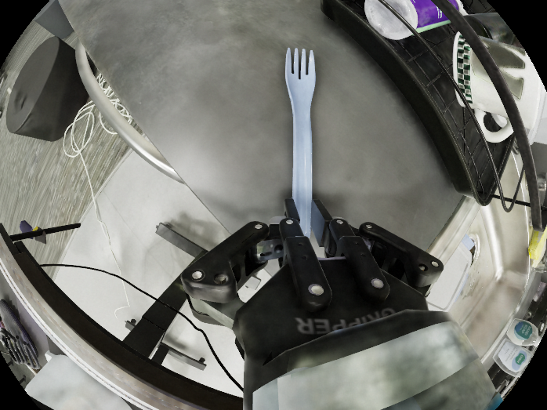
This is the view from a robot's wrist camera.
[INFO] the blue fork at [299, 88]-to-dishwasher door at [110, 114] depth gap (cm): 6
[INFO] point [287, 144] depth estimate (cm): 17
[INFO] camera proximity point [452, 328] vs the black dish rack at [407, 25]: point [452, 328]
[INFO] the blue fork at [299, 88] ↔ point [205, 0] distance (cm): 17
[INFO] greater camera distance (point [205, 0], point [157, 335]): point [157, 335]
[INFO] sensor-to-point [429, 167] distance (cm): 18
